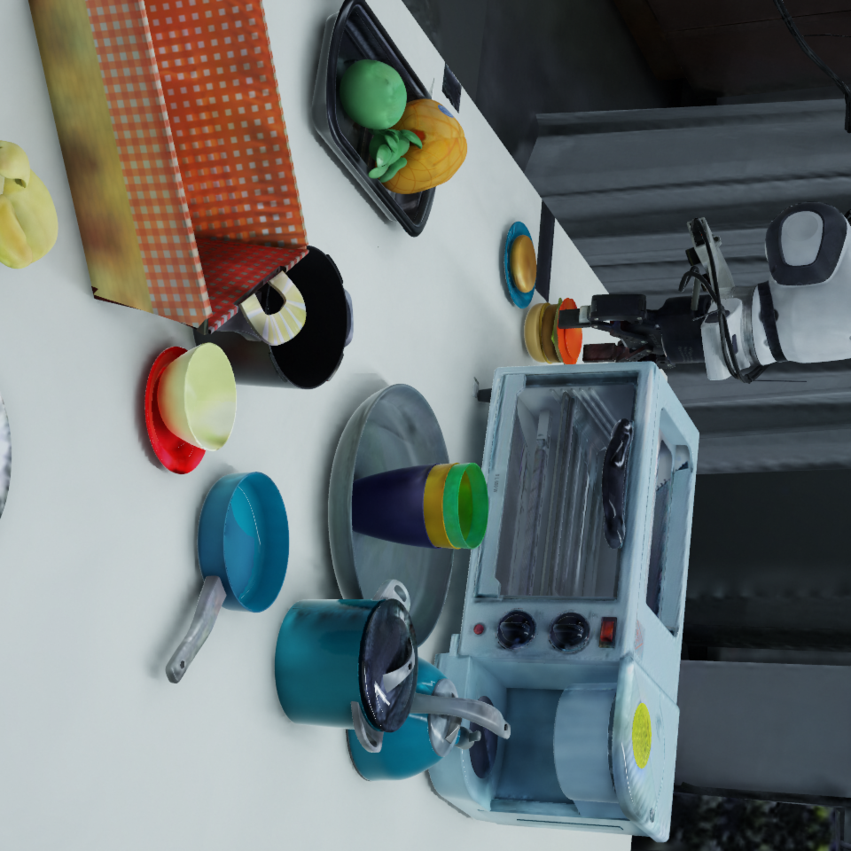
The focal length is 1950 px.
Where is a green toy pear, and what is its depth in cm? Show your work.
Pixel: (378, 107)
Edge pixels: (341, 78), (404, 110)
Size in pixels = √((404 − 341)² + (110 − 78)²) = 71 px
Actual size ≈ 6.3 cm
Depth = focal length × actual size / size in pixels = 1950 × 6.3 / 71 = 173.0 cm
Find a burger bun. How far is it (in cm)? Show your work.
Pixel: (526, 258)
Edge pixels: (523, 235), (523, 292)
Size in pixels = 292 − 235 = 57 px
Actual size ≈ 6.4 cm
Depth = focal length × actual size / size in pixels = 1950 × 6.4 / 57 = 218.9 cm
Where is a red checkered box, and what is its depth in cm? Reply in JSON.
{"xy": [145, 135], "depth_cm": 131.9}
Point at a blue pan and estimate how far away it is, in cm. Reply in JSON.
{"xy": [250, 557], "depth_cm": 161.2}
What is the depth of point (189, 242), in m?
1.331
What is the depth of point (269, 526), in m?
1.620
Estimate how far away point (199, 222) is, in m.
1.506
